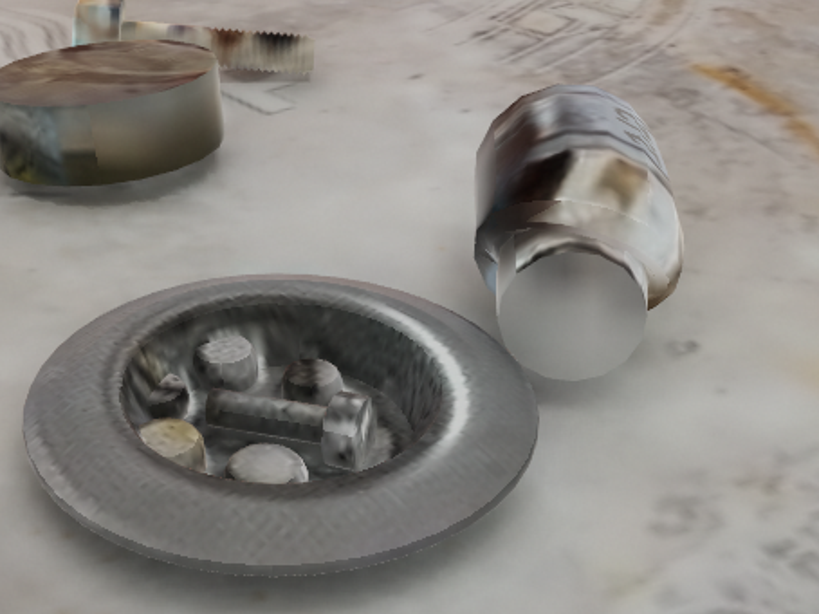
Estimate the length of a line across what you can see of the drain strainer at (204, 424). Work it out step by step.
True span ≈ 6.4 cm
Edges: (23, 424), (539, 424)
Apparent span = 539 - 23 = 516 px
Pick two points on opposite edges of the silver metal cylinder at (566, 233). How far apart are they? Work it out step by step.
True span ≈ 3.0 cm
Edges: (476, 264), (674, 198)
Apparent span = sqrt((674 - 476)^2 + (264 - 198)^2) = 209 px
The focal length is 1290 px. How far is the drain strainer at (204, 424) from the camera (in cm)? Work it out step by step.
Distance from the camera = focal length * true span / apparent span = 1290 * 6.4 / 516 = 16.0 cm
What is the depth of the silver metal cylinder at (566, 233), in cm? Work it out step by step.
Distance from the camera = focal length * true span / apparent span = 1290 * 3.0 / 209 = 18.5 cm
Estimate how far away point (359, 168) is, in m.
0.247
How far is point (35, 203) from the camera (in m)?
0.232
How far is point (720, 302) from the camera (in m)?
0.204
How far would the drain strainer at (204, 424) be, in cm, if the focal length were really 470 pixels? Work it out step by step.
Distance from the camera = focal length * true span / apparent span = 470 * 6.4 / 516 = 5.8 cm
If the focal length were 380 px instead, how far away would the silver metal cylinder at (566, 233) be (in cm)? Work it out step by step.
Distance from the camera = focal length * true span / apparent span = 380 * 3.0 / 209 = 5.5 cm
